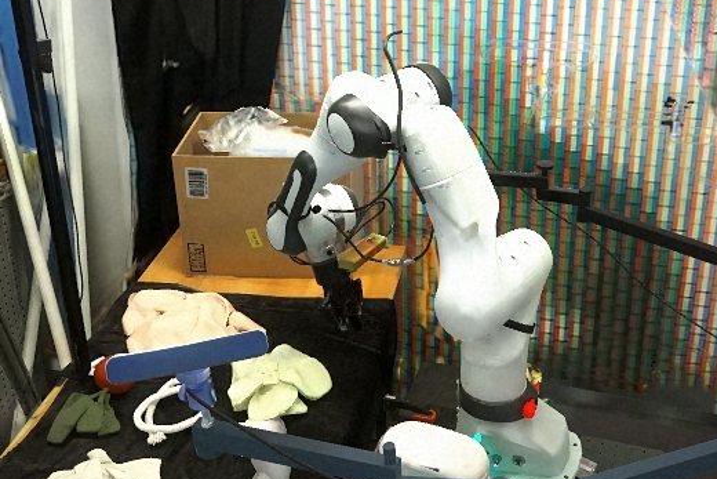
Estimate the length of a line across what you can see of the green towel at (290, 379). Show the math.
Real span: about 20.1 cm
Endpoints: (230, 401), (324, 367)
Span in the image = sqrt((324 - 230)^2 + (401 - 367)^2) = 100 px
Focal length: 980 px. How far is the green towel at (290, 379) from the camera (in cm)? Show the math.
Depth = focal length * real span / span in the image = 980 * 20.1 / 100 = 197.0 cm
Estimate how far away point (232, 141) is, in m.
2.28
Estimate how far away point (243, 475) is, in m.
1.71
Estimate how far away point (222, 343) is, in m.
1.10
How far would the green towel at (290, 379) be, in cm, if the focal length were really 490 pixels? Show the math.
Depth = focal length * real span / span in the image = 490 * 20.1 / 100 = 98.5 cm
